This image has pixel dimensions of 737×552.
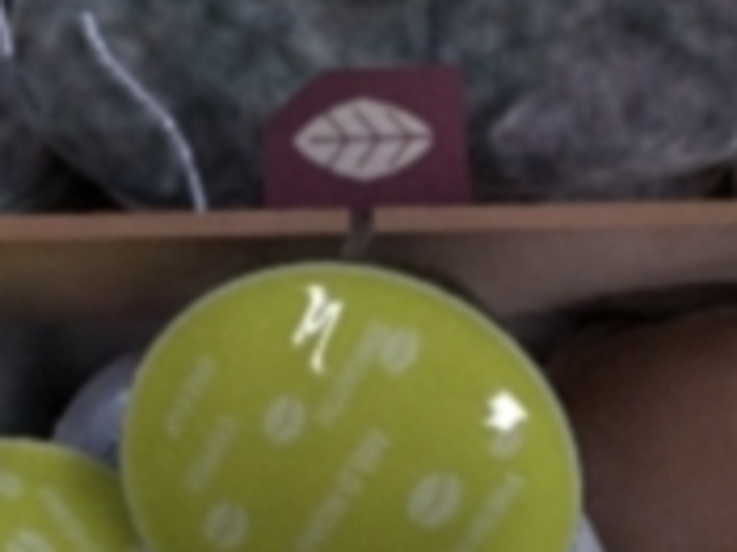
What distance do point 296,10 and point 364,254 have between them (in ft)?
0.11

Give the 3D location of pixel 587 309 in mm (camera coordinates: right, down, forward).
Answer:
(35, 5, 218)

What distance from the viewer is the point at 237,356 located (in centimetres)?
14.9

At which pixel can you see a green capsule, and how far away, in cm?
(347, 440), 14.7 cm

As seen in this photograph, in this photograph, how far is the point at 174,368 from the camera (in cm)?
15.3

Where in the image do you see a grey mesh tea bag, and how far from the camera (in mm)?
(141, 61), 161 mm

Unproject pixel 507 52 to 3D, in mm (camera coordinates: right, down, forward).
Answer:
(19, -30, 185)

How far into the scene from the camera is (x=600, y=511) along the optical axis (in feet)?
0.60

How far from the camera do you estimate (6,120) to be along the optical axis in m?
0.17

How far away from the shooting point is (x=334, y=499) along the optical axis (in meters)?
0.15

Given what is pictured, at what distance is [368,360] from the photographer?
145mm

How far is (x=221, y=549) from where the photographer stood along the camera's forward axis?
0.516 ft

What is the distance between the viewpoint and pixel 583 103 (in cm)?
17.9
